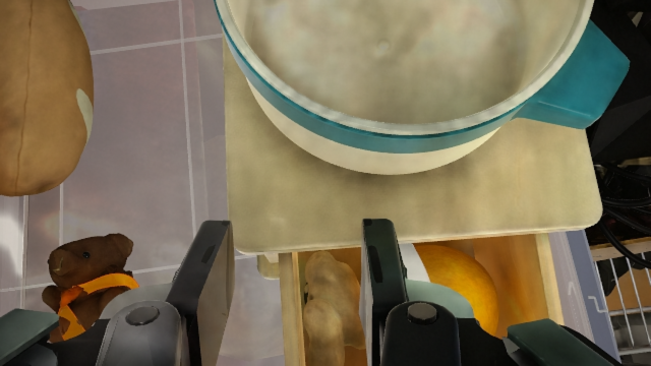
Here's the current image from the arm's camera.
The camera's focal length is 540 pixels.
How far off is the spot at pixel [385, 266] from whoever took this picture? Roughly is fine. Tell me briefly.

11 centimeters from the camera.

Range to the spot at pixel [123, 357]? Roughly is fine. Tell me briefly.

Maybe 8 centimeters.

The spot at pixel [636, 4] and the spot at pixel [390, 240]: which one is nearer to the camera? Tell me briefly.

Closer: the spot at pixel [390, 240]

